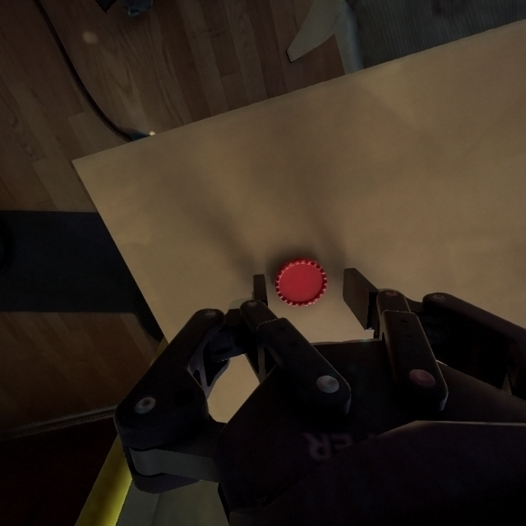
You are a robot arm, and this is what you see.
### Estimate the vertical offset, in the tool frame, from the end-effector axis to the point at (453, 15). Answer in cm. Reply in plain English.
The up/down move of the end effector in its own frame that lines it up with the point at (453, 15) is 24.8 cm up.

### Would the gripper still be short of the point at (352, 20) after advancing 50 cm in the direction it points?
No.

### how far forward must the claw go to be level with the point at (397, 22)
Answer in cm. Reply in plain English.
About 24.3 cm, forward only.

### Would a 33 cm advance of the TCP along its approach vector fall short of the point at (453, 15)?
No.

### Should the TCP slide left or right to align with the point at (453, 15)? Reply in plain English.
Right!

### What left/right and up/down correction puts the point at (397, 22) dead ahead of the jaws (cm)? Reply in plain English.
The offset is 14.9 cm to the right and 23.6 cm up.

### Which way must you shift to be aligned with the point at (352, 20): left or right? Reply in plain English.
I'm going with right.

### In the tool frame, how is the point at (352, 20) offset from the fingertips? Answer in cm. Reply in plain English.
In the gripper frame, the offset from the fingertips to the point at (352, 20) is 10.5 cm to the right, 25.3 cm up and 28.2 cm forward.

